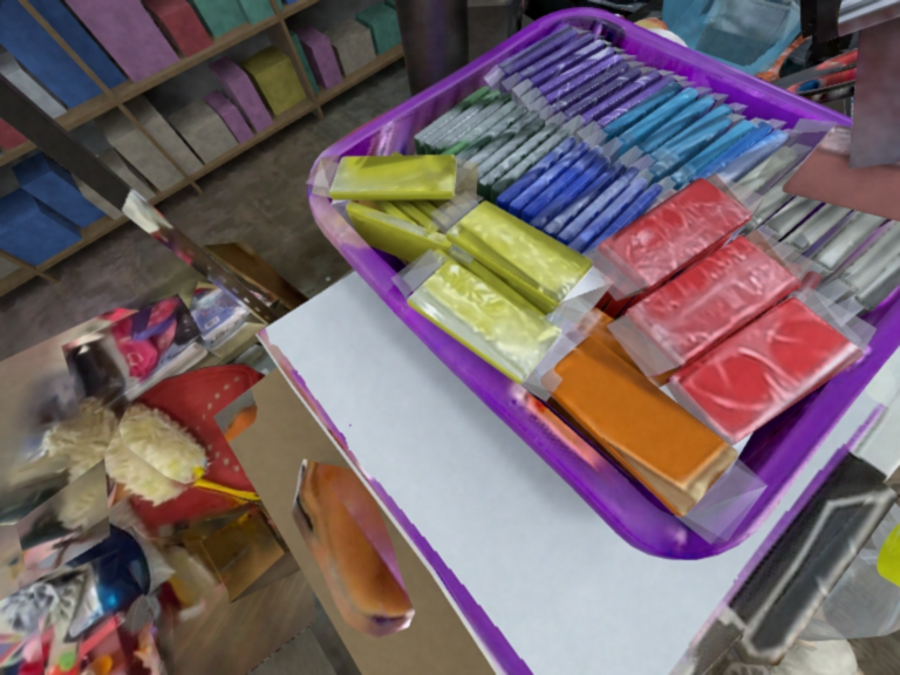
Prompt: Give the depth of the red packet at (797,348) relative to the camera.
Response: 141 millimeters

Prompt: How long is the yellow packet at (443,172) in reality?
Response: 93 millimeters

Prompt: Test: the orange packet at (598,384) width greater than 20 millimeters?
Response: Yep

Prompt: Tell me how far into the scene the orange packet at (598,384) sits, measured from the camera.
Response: 144 millimeters

